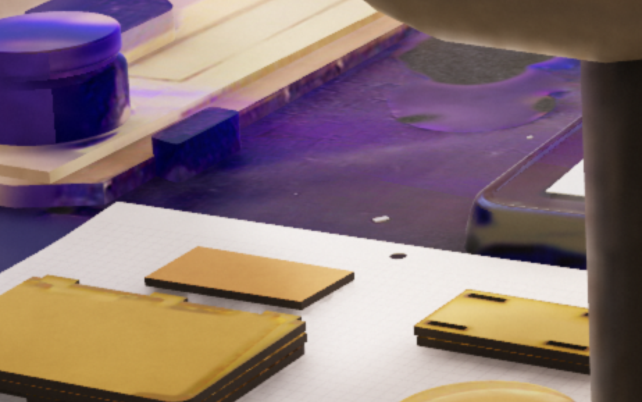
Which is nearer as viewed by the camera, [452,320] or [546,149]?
[452,320]

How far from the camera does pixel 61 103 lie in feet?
3.762

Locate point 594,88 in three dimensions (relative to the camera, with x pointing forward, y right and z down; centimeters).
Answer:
(51.7, 4.5, -1.8)

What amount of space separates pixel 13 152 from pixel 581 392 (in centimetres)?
29.6

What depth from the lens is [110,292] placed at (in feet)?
3.298

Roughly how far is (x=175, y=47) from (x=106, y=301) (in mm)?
287

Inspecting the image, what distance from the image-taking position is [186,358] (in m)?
0.948

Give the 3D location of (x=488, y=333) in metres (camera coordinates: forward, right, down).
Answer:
(0.961, 0.051, 0.040)

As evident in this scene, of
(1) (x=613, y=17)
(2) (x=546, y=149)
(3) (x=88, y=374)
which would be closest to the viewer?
(1) (x=613, y=17)

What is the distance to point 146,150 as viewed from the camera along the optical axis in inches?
45.42

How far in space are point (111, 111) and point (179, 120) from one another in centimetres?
3.6

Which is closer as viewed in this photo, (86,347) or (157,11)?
(86,347)

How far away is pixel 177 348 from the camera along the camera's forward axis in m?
0.956

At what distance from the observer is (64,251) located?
1076mm

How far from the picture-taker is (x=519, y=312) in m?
0.976

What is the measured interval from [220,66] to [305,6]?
0.300ft

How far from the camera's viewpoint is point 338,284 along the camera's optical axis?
1.022m
